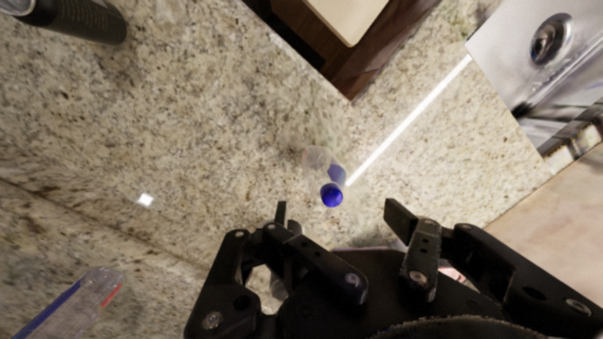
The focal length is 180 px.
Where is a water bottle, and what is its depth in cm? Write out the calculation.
Position in the image: (89, 297)
Edges: (58, 296), (87, 329)
Apparent span = sqrt((87 - 58)^2 + (329 - 296)^2) = 44 px
Real span: about 6.8 cm
Depth = focal length * real span / apparent span = 180 * 6.8 / 44 = 27.8 cm
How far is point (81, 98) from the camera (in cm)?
33.8
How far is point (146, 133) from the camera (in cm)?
36.8
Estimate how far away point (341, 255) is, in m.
0.091
